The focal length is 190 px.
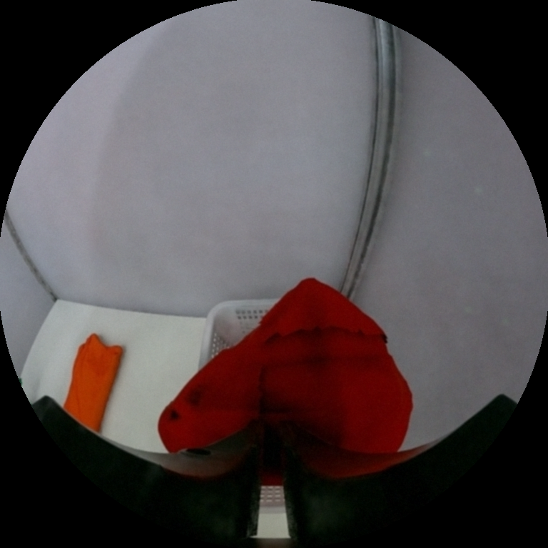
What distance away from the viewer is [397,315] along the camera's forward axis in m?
0.208

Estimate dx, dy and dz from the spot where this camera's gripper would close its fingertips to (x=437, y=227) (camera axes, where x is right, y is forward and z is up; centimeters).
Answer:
(15.9, 3.8, 12.4)

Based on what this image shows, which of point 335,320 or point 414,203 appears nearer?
point 335,320

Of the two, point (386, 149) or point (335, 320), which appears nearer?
point (335, 320)

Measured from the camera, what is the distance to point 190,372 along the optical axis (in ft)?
1.105

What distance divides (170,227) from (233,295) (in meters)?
0.194

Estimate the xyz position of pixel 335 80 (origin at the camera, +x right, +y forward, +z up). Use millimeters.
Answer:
(75, 137, 237)

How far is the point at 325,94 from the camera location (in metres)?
0.153

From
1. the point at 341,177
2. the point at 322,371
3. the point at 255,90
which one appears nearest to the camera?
the point at 322,371

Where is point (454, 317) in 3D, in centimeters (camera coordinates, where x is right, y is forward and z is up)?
(15.9, 11.0, -3.8)

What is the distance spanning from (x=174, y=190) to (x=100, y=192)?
17.1 centimetres

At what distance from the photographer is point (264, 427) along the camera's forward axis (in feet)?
0.238

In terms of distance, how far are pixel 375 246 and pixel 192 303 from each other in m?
0.412

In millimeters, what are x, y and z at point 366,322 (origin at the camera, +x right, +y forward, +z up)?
(52, 96, -27)

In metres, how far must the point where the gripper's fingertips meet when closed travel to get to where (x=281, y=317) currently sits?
0.057

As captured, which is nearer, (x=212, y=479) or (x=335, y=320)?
(x=212, y=479)

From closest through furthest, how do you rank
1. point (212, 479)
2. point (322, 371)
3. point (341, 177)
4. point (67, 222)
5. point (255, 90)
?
point (212, 479) → point (322, 371) → point (255, 90) → point (341, 177) → point (67, 222)

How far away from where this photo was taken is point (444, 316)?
125 millimetres

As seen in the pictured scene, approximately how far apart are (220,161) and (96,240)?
13.80 inches

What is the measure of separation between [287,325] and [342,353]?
0.032 metres

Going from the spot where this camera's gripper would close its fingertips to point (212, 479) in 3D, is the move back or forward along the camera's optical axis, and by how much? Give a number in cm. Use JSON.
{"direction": "back", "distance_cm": 8.1}

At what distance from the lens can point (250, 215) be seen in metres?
0.278

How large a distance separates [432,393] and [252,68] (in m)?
0.411

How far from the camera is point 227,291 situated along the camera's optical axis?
1.304 feet

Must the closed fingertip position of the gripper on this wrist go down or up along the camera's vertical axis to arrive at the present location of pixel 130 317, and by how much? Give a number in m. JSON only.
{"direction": "down", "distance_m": 0.046}

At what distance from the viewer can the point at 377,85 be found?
0.417 feet

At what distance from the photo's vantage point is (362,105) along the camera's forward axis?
15.6 centimetres
